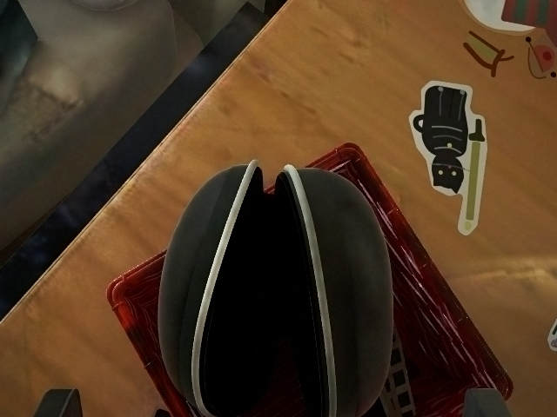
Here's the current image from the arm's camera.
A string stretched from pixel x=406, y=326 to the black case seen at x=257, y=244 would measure 138 millimetres.
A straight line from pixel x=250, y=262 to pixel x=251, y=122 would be 150 millimetres long.
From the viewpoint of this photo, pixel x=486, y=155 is 398 millimetres away.
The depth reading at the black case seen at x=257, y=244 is 237 millimetres.
